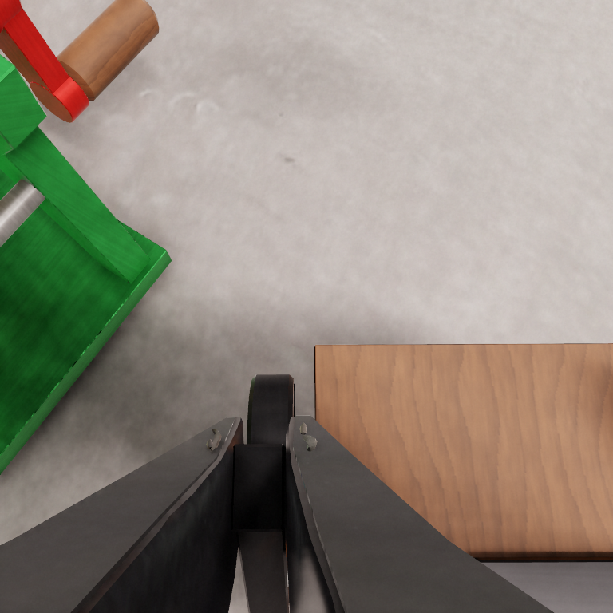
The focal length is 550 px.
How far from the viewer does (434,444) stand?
10.4cm

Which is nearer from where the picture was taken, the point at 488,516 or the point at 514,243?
the point at 488,516

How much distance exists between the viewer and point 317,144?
232 millimetres

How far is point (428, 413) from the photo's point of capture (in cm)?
10.5

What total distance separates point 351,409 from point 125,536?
69 millimetres

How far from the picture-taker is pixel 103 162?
0.23m

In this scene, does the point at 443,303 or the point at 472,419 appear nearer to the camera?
the point at 472,419

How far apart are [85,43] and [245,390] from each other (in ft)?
0.42

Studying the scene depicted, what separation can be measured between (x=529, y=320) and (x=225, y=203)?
0.13 meters

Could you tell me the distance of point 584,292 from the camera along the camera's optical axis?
0.21 metres

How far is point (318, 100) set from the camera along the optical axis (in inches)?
9.43

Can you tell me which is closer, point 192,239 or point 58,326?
point 58,326

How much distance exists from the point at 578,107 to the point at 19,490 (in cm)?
26.6

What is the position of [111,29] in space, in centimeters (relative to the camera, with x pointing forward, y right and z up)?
(18.6, -6.6, 9.4)

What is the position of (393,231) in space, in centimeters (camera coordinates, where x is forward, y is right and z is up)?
(21.8, 3.5, 3.0)

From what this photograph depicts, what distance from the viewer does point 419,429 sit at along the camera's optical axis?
10.4cm

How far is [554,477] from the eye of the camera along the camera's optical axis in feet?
0.33

